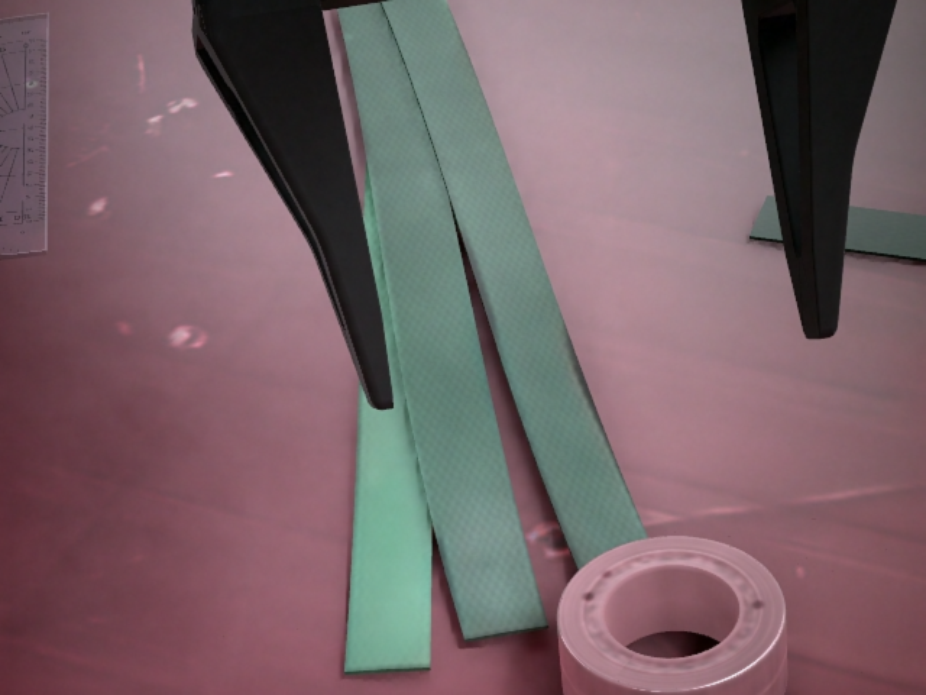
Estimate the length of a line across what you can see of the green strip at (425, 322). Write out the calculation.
Physical size ≈ 1.7 cm
Edge pixels: (393, 330), (472, 311)
Apparent size = √((472 - 393)² + (330 - 311)²) = 81 px
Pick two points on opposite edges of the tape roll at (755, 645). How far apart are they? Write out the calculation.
Physical size ≈ 4.1 cm
Edge pixels: (557, 615), (785, 615)
Apparent size = 785 - 557 = 228 px
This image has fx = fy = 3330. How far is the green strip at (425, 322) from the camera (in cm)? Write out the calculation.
Depth = focal length · physical size / apparent size = 3330 · 1.7 / 81 = 69.9 cm
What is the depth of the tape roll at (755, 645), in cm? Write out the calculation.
Depth = focal length · physical size / apparent size = 3330 · 4.1 / 228 = 59.9 cm
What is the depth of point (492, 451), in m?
0.66
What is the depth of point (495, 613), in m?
0.63
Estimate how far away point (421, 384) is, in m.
0.68
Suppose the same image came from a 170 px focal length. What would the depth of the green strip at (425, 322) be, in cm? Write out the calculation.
Depth = focal length · physical size / apparent size = 170 · 1.7 / 81 = 3.6 cm
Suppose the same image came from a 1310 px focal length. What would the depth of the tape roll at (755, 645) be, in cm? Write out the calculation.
Depth = focal length · physical size / apparent size = 1310 · 4.1 / 228 = 23.6 cm
